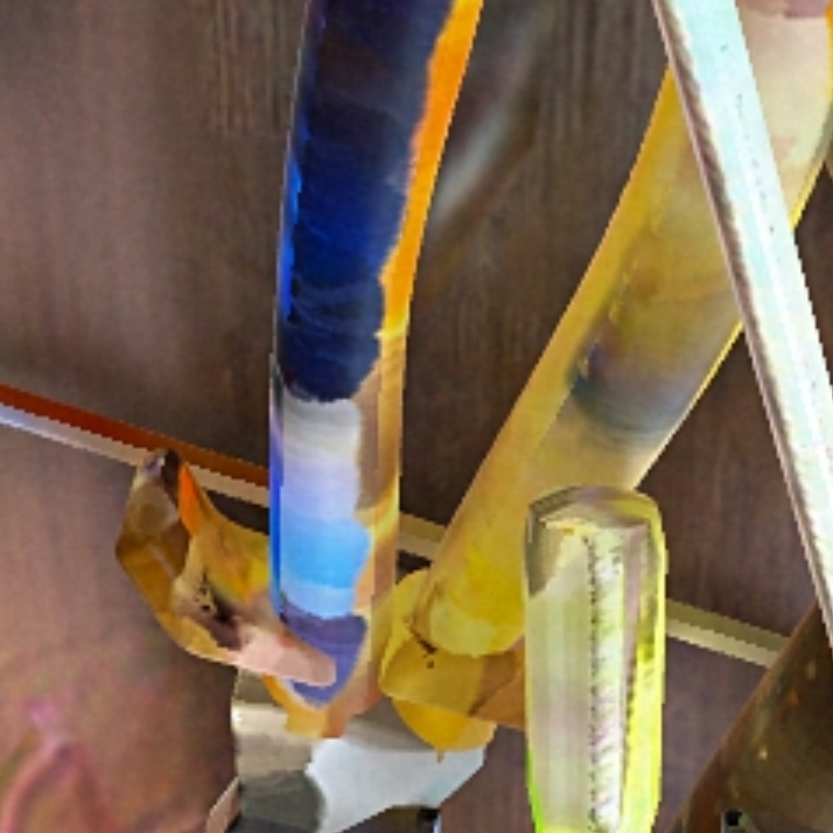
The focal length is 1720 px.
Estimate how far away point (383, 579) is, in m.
0.203
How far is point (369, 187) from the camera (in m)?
0.166
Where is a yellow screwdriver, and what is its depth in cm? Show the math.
Location: (600, 663)
Opposite edges: (529, 719), (661, 719)
Apparent span = 661 - 529 = 132 px
Physical span ≈ 1.4 cm
Distance = focal length · physical span / apparent span = 1720 · 1.4 / 132 = 18.2 cm
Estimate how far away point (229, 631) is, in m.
0.201
